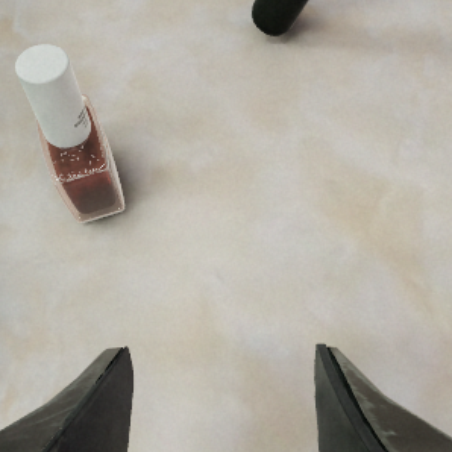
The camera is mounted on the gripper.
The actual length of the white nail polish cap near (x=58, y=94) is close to 3.3 centimeters.
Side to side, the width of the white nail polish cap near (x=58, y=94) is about 1.5 centimeters.
